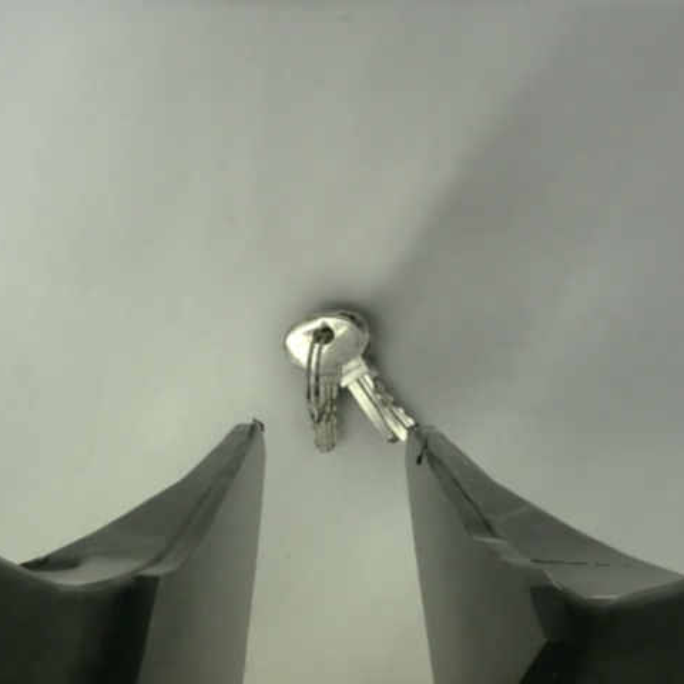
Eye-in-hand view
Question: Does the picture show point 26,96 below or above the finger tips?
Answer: Above.

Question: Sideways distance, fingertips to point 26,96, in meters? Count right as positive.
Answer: -0.073

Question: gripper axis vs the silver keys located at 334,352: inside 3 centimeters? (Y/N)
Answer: Y.

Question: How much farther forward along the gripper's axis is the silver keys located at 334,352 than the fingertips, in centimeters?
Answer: 3.3

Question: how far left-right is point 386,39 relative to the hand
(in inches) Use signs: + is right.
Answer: +0.4

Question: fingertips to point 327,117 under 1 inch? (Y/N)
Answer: N.

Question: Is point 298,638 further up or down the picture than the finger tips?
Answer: Down.

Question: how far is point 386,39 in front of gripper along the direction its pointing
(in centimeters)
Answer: 7.0

